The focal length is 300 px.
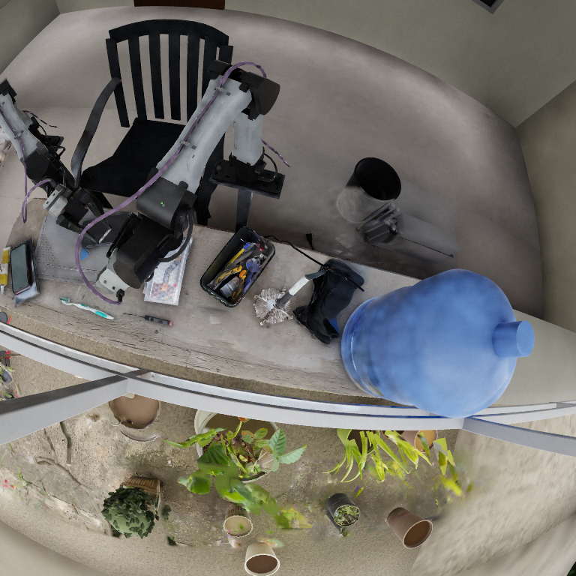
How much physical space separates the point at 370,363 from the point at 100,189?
1055mm

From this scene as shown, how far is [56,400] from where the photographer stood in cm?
22.1

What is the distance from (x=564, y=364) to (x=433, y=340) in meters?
1.313

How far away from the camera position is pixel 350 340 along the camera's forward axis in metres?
0.718

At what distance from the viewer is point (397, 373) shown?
0.498 meters

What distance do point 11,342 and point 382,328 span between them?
2.442 ft

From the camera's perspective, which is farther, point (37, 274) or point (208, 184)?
point (208, 184)

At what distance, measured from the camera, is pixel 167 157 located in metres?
0.374

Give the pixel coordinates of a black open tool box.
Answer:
[244, 235]

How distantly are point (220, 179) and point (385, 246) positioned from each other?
0.891m

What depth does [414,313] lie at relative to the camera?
46.8 cm

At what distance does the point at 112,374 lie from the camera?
0.423m

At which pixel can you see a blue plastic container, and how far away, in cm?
(469, 326), 40.7 cm

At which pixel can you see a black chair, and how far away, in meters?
(147, 133), 0.995 meters

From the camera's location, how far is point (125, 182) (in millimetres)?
916

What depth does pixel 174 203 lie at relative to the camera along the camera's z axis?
38.2 centimetres

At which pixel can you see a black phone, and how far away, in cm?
(22, 255), 62.6 cm

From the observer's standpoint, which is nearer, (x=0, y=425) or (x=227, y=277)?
(x=0, y=425)

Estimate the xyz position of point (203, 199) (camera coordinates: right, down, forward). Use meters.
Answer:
(-0.275, -0.290, 0.911)

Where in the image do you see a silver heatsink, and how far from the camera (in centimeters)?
(262, 307), 72.7 centimeters

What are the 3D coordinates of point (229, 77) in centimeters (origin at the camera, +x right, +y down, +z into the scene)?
(-8.6, -31.2, 35.7)
